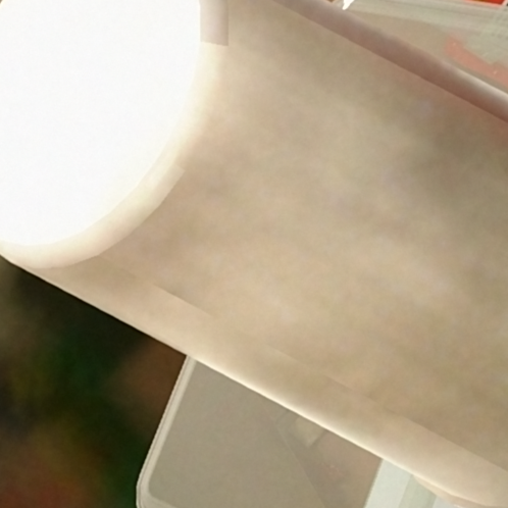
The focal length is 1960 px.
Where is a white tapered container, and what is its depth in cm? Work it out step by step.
Position in the image: (282, 241)
Opposite edges: (212, 368), (395, 35)
Size in the image = √((395 − 212)² + (368 − 35)²) = 380 px
True size ≈ 7.0 cm
Distance = focal length × true size ÷ size in the image = 1960 × 7.0 ÷ 380 = 36.1 cm
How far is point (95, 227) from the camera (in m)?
0.32
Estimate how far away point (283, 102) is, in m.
0.33
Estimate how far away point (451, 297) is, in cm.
36.3
